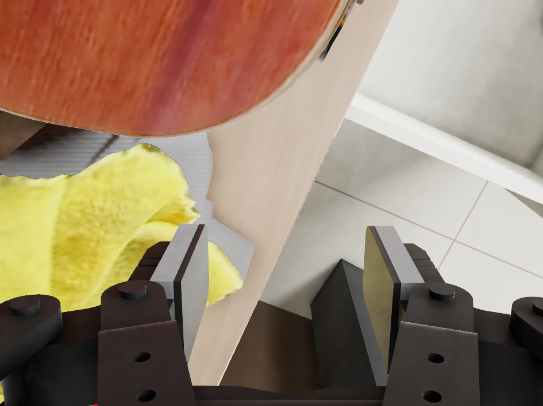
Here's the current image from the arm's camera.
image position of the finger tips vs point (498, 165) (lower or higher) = Lower
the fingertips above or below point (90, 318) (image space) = Above
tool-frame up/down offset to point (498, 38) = 44 millimetres up
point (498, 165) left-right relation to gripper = Right
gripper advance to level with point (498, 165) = 266 millimetres
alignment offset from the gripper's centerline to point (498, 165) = 158 millimetres right / 44 millimetres down
